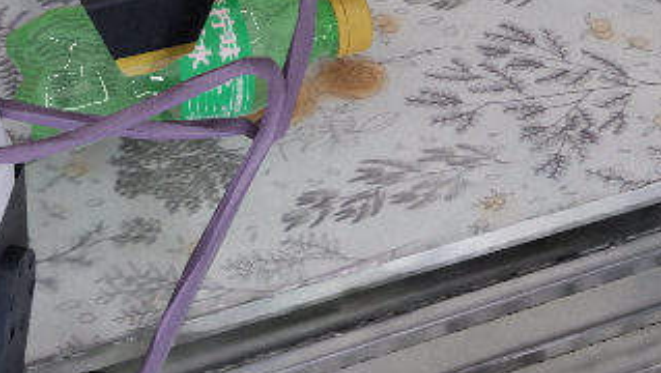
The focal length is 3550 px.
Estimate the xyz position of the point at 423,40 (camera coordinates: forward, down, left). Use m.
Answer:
(1.616, -0.067, -0.043)

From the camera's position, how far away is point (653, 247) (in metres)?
1.523

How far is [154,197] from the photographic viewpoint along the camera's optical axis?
153.2 centimetres

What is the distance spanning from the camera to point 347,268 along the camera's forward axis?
1.504 m

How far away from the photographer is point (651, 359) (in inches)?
58.00

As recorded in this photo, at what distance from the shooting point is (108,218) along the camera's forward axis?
1.521m

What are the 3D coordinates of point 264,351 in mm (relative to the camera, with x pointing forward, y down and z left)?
(1497, 69, 28)

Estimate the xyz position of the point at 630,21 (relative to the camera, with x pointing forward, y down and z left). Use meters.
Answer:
(1.631, -0.076, -0.138)

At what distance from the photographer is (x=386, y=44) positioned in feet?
5.291

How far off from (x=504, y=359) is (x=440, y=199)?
0.096 m

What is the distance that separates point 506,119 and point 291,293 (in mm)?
148

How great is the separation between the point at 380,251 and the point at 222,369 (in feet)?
0.280

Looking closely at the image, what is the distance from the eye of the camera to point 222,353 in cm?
149.6

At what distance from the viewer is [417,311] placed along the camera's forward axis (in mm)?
1489

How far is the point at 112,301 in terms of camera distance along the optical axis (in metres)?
1.484

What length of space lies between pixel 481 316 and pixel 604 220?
0.095m
